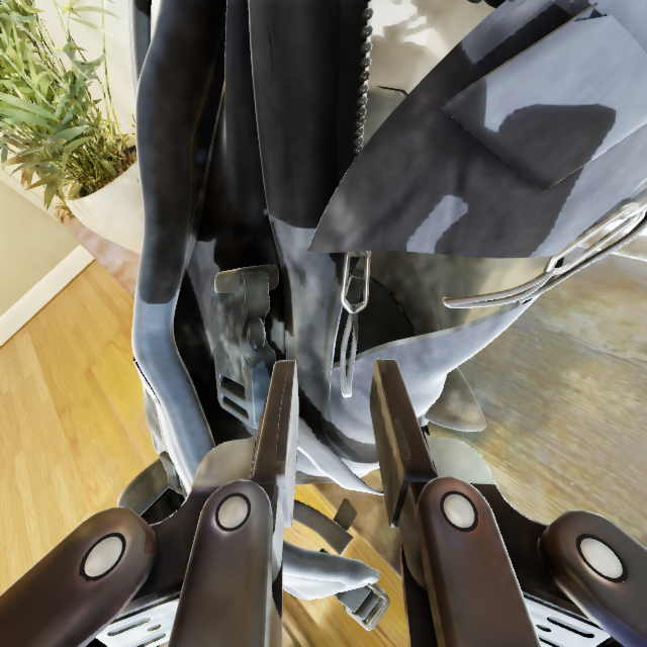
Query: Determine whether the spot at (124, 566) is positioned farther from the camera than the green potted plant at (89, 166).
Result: No.
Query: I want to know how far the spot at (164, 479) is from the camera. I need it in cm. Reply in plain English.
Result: The spot at (164, 479) appears at a camera distance of 16.4 centimeters.
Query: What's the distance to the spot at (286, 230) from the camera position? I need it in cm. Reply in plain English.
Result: The camera's distance to the spot at (286, 230) comes out to 8.8 centimeters.
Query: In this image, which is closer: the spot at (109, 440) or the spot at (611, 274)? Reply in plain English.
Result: Of the spot at (109, 440) and the spot at (611, 274), the camera is closer to the spot at (611, 274).
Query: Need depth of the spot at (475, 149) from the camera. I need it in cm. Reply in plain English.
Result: The depth of the spot at (475, 149) is 6.3 centimeters.
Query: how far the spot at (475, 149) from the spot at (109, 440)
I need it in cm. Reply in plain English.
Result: The Euclidean distance from the spot at (475, 149) to the spot at (109, 440) measures 183.0 centimeters.
